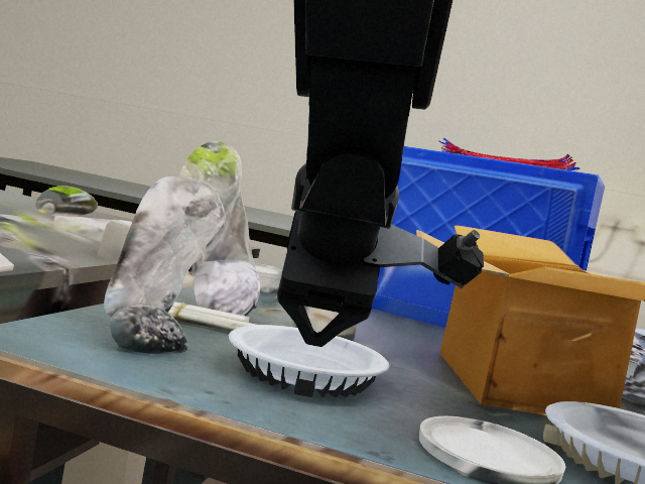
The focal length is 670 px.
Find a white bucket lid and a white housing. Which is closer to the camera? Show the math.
White bucket lid: at (472, 438), depth: about 57.4 cm
White housing: at (577, 427), depth: about 64.5 cm
Compare the depths: 57.4 < 64.5
Closer: white bucket lid
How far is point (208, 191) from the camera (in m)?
0.784
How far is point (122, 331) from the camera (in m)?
0.642
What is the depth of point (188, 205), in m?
0.768
